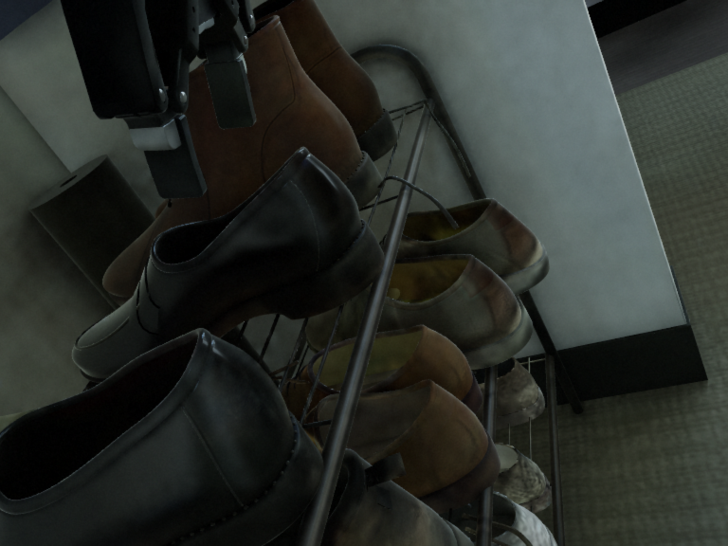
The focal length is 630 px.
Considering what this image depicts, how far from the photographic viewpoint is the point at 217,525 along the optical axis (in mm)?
288

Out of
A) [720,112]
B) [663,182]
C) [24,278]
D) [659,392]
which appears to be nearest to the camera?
[24,278]

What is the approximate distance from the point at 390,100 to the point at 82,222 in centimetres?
41.6

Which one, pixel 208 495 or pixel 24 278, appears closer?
pixel 208 495

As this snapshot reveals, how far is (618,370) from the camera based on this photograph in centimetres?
93.3

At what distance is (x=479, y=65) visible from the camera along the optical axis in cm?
71.2

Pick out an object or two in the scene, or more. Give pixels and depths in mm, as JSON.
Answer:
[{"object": "dark shoe", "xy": [201, 281], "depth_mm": 442}, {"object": "shoe rack", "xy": [319, 507], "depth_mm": 309}]

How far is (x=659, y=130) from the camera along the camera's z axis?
149.6 centimetres

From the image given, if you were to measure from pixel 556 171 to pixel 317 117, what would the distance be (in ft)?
1.178

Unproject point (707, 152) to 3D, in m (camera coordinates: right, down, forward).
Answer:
(0.704, -0.248, 1.339)

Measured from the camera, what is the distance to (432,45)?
708mm

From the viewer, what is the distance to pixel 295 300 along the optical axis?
1.482ft

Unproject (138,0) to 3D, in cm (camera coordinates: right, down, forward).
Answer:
(-8.2, -9.9, 22.5)

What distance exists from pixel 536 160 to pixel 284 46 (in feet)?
1.221

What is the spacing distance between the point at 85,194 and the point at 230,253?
0.443 meters

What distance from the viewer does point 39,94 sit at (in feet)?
2.770

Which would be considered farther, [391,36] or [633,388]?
[633,388]

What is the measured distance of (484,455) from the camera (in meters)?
0.527
